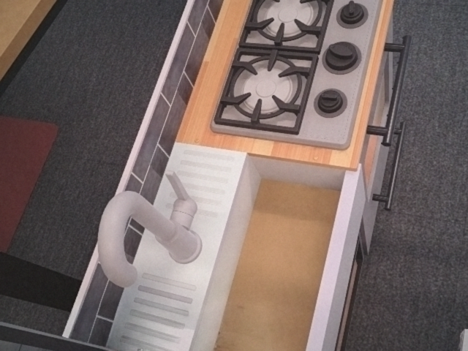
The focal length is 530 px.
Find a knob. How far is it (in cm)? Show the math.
Location: (327, 102)
Endpoints: (318, 101), (342, 101)
Size in pixels = 342 - 318 = 24 px
Real size ≈ 3.5 cm
Distance = focal length · real size / size in pixels = 530 · 3.5 / 24 = 77.3 cm
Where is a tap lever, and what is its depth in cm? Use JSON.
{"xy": [184, 204], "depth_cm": 71.8}
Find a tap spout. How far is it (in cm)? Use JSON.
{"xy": [108, 235], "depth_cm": 54.0}
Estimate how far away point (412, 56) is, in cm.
137.9
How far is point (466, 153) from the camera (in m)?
1.240
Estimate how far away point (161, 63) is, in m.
1.593
